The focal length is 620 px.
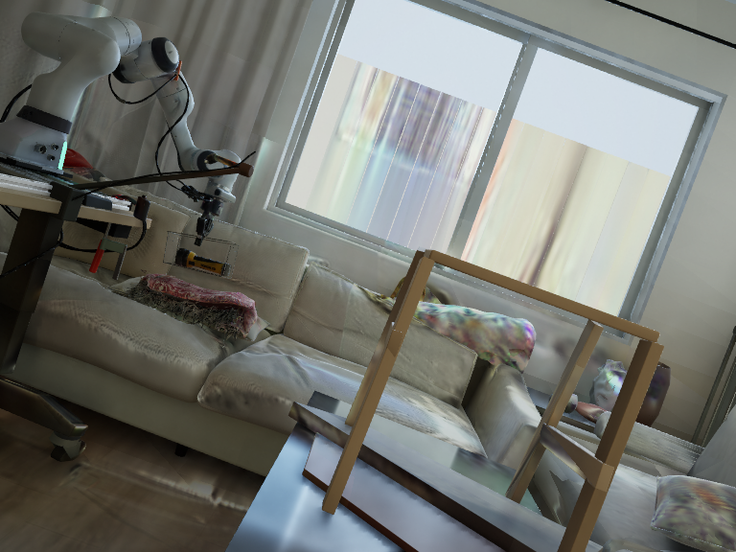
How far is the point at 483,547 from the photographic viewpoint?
108.1cm

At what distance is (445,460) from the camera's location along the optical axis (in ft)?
5.005

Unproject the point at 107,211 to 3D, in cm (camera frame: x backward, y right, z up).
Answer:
(-154.9, -64.8, 16.1)

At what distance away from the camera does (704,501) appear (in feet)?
5.322

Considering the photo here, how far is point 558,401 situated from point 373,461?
0.416 meters

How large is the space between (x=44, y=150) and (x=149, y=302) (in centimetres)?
70.5

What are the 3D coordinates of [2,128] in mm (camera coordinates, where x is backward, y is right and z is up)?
(-1536, -904, 364)

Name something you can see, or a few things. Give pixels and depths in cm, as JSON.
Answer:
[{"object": "clear box", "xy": [219, 256], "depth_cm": 223.5}, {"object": "red patterned folded blanket", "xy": [209, 303], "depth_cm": 221.5}]

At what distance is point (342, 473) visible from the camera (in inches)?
39.83

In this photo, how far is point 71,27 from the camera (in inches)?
62.56

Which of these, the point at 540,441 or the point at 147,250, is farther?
the point at 147,250

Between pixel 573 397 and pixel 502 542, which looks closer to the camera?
pixel 502 542

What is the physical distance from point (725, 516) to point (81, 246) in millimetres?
2312

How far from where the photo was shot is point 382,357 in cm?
103.2

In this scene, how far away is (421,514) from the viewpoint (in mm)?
1122

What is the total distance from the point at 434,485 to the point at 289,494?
0.324m

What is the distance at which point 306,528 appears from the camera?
94.6 centimetres
